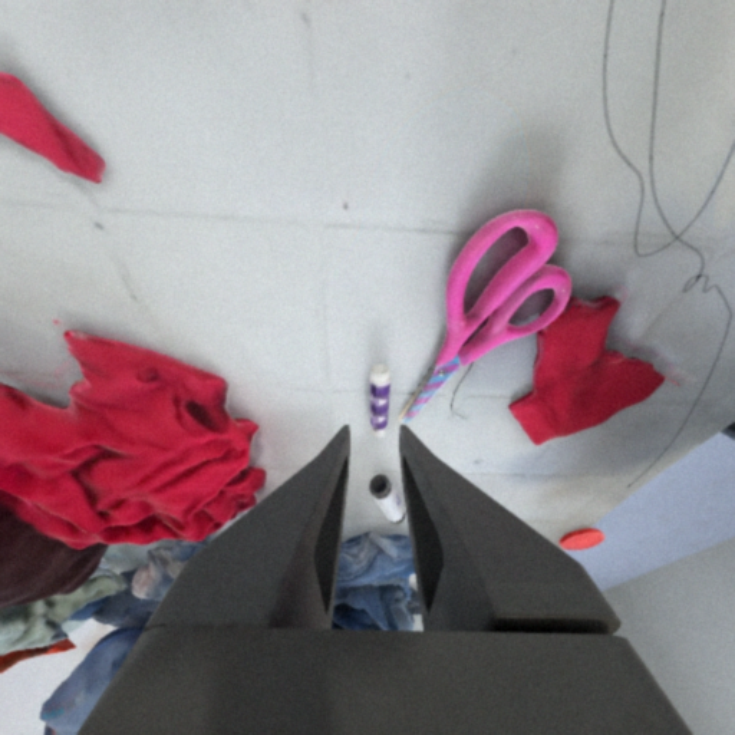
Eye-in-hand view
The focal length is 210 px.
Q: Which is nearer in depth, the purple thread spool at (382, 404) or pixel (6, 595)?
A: The purple thread spool at (382, 404).
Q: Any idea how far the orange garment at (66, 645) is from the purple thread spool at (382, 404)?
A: 0.545 meters.
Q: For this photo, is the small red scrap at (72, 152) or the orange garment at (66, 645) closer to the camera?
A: The small red scrap.
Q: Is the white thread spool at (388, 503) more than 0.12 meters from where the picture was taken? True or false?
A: True.
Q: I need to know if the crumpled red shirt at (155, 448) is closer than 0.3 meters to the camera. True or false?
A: True.
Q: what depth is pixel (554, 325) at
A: 0.113 meters.
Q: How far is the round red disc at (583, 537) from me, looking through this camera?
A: 0.266 meters.
